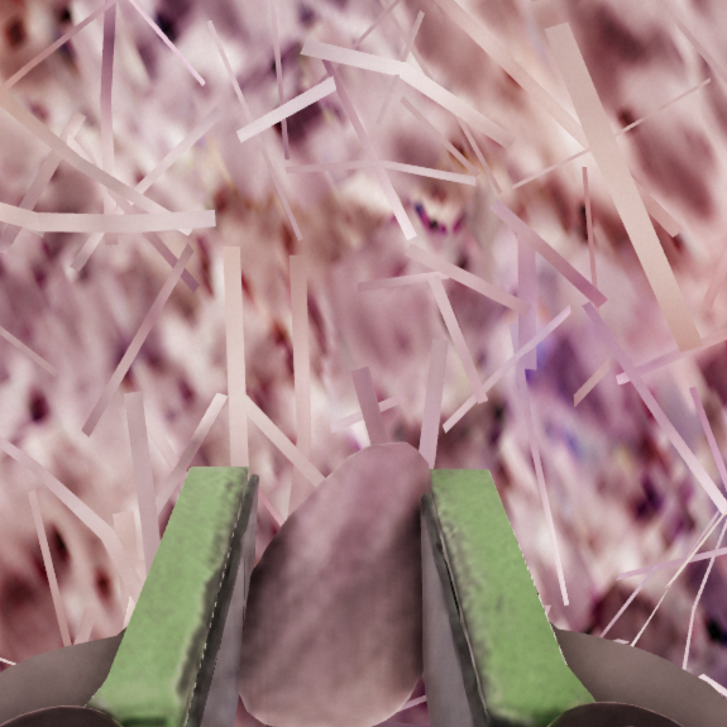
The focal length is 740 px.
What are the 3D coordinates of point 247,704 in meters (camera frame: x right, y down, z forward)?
(-0.013, 0.036, 0.085)

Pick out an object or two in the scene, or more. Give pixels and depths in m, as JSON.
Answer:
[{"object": "small stone", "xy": [306, 650], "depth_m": 0.081}]

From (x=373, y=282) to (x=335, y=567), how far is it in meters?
0.095

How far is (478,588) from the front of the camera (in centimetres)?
6.7

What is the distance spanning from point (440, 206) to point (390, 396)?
0.045 m

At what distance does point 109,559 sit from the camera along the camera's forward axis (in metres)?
0.168

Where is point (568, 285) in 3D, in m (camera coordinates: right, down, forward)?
(0.047, -0.019, 0.173)

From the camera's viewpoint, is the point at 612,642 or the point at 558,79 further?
the point at 558,79

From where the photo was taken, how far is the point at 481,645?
0.198 ft

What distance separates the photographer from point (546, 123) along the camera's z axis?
0.575ft

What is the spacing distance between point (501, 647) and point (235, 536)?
2.8 centimetres

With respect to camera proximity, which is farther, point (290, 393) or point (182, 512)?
point (290, 393)

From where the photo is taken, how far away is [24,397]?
0.544ft

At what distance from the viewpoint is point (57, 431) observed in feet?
0.542

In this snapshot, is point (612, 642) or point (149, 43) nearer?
point (612, 642)

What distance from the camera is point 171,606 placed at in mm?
64

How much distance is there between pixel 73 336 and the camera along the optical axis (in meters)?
0.165

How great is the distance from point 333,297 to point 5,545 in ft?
0.302
